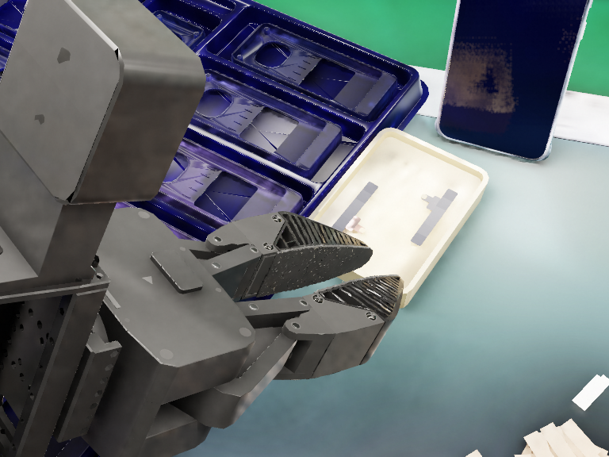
Looking through the camera, point [101, 277] is about 27.1 centimetres away.
The z-distance from the camera to the heaped strip seen at [553, 433] is 44.0 centimetres.
From the camera's viewpoint, the closer of point [361, 91] and point [384, 409] is point [384, 409].
